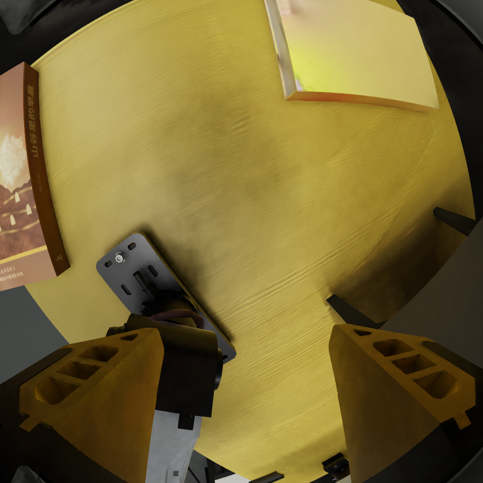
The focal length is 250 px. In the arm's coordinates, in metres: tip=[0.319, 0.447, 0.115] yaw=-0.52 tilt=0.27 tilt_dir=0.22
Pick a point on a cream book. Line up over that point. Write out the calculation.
Cream book: at (342, 56)
Where the gripper would land: (209, 234)
Error right in the image ≈ 0.164 m
Error up in the image ≈ 0.219 m
Image right, in the arm's axes = (cos(yaw), sin(yaw)) = (cos(-0.52), sin(-0.52)) = (0.868, -0.497)
Image up, in the arm's axes = (-sin(yaw), cos(yaw)) = (0.497, 0.868)
Move = error right × image right + error up × image up = 0.164 × (0.868, -0.497) + 0.219 × (0.497, 0.868) = (0.251, 0.109) m
New position = tip + move = (0.319, 0.447) + (0.251, 0.109) = (0.570, 0.556) m
Length of the move = √(0.251² + 0.109²) = 0.274 m
Lined up before the move (within 0.02 m)? 0.274 ≥ 0.02, so no
